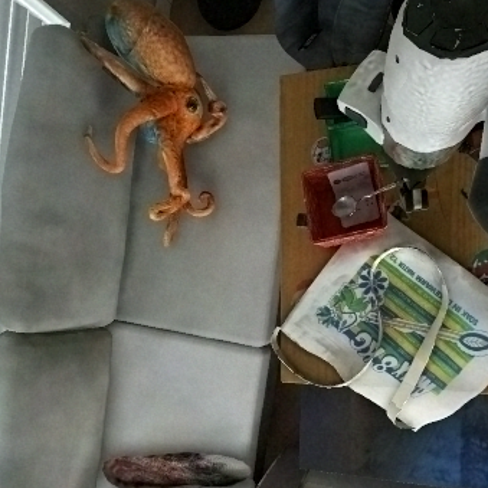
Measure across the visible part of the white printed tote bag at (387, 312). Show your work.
Actual span ≈ 35.3 cm
Edge pixels: (326, 265), (485, 388)
Span in the image = sqrt((485 - 326)^2 + (388 - 265)^2) = 201 px
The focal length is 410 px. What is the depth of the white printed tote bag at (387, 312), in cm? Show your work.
Distance = focal length * actual span / span in the image = 410 * 35.3 / 201 = 72.0 cm
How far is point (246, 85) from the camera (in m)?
1.36
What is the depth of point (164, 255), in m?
1.45
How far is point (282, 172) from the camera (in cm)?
80.2
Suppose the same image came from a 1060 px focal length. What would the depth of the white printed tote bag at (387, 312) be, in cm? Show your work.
Distance = focal length * actual span / span in the image = 1060 * 35.3 / 201 = 186.2 cm
